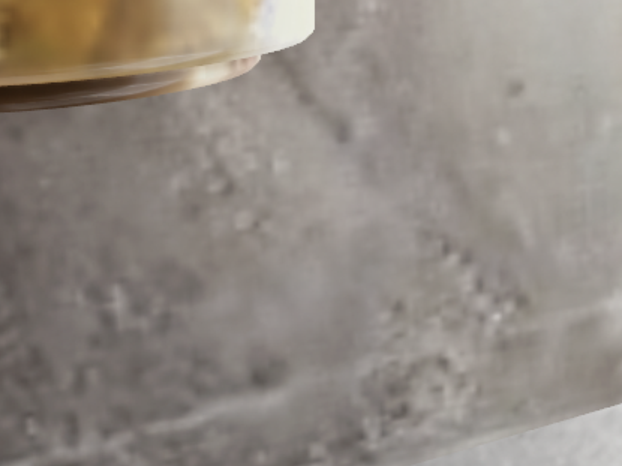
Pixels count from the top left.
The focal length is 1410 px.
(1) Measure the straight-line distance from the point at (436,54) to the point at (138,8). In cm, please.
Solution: 10.0
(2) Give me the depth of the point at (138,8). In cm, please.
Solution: 14.8
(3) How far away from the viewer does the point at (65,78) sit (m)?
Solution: 0.146
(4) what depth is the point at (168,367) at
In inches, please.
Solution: 9.5
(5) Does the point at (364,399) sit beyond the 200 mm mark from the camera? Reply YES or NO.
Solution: YES.
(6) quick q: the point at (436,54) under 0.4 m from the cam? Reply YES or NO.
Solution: YES.
